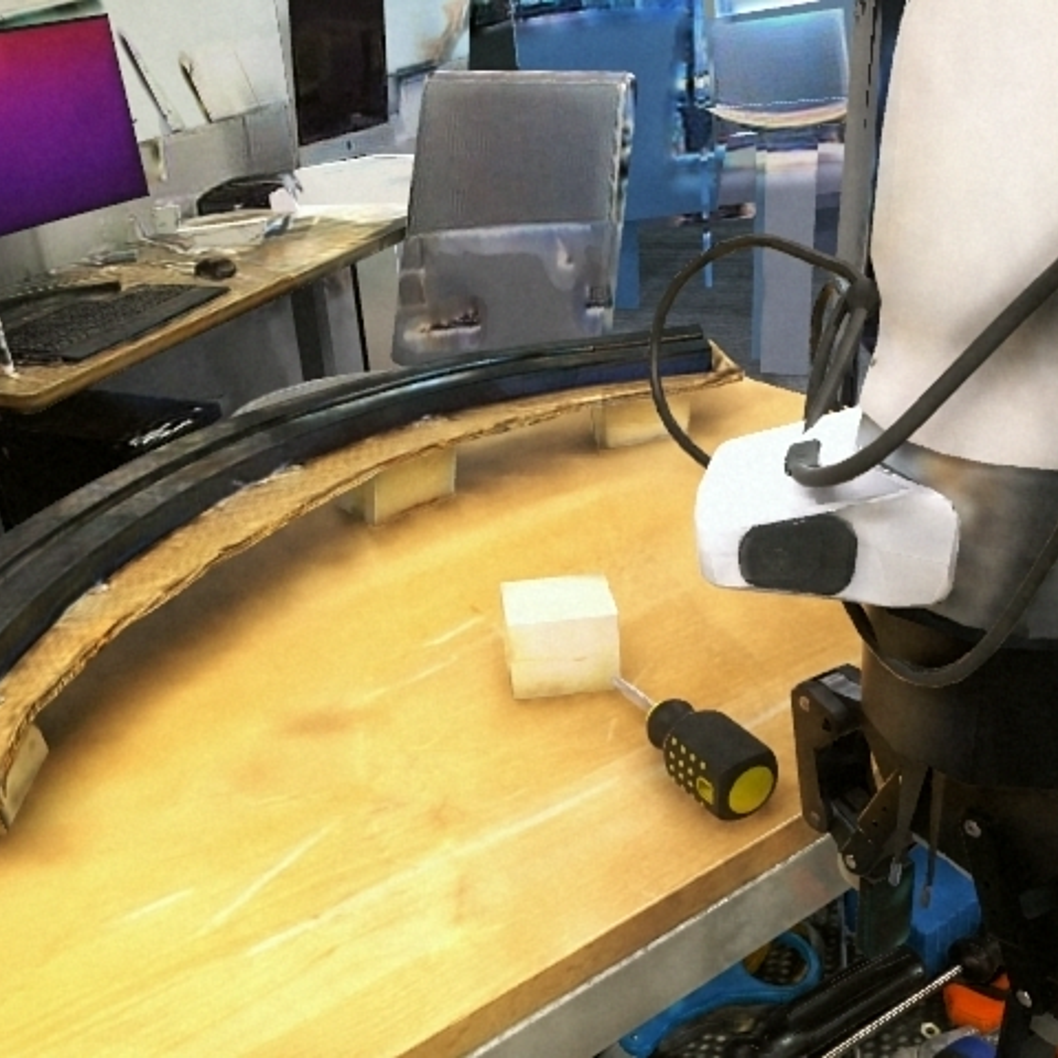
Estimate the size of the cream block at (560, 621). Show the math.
Actual span ≈ 5.8 cm
Opposite edges: (556, 577), (567, 694)
Span in the image = √((567 − 556)² + (694 − 577)²) = 118 px
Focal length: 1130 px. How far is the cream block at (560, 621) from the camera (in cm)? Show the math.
Depth = focal length × actual span / span in the image = 1130 × 5.8 / 118 = 55.5 cm
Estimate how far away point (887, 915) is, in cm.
41.6
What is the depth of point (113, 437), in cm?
208.5
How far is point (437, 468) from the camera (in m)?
0.761
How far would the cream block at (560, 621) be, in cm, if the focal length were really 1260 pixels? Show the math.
Depth = focal length × actual span / span in the image = 1260 × 5.8 / 118 = 61.9 cm
